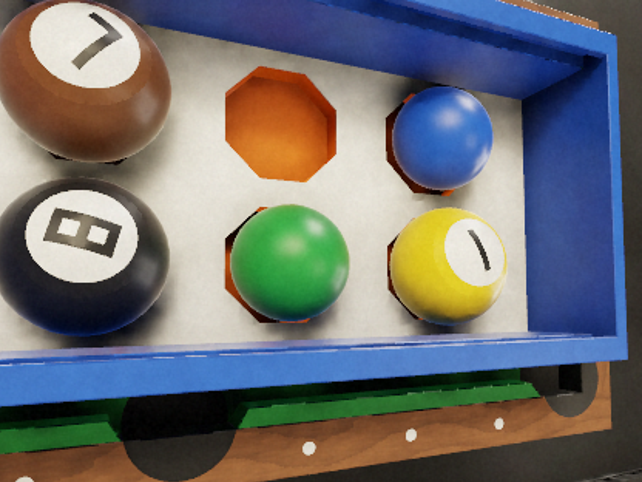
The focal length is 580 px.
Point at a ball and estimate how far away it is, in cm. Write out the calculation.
Position in the image: (457, 243)
Opposite edges: (449, 207), (449, 325)
Apparent size = 325 - 207 = 118 px
Actual size ≈ 3.3 cm
Depth = focal length × actual size / apparent size = 580 × 3.3 / 118 = 16.2 cm
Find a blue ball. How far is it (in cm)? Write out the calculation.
Position in the image: (435, 158)
Opposite edges: (406, 174), (478, 101)
Apparent size = √((478 - 406)² + (174 - 101)²) = 103 px
Actual size ≈ 2.9 cm
Depth = focal length × actual size / apparent size = 580 × 2.9 / 103 = 16.3 cm
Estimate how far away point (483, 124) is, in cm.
16.2
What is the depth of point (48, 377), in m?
0.096
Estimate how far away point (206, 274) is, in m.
0.145
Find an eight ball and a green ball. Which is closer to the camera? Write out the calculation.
Eight ball: pixel (113, 247), depth ≈ 11.3 cm
Green ball: pixel (267, 264), depth ≈ 13.3 cm
Comparison: 11.3 < 13.3
Closer to the camera: eight ball
